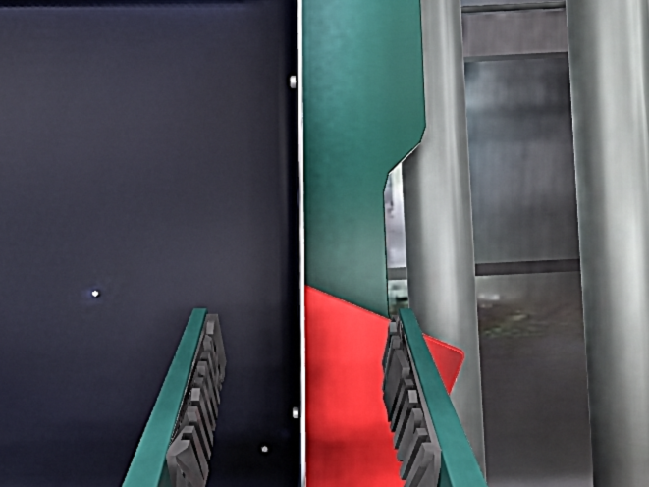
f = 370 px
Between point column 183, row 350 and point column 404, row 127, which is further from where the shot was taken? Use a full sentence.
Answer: Comparing point column 183, row 350 and point column 404, row 127, the more distant object is point column 404, row 127.
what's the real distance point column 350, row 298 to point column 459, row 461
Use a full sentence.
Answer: Measured in 3D, the distance from point column 350, row 298 to point column 459, row 461 is 12.1 centimeters.
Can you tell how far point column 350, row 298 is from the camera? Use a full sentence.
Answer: From where the picture was taken, point column 350, row 298 is about 19.4 centimeters away.
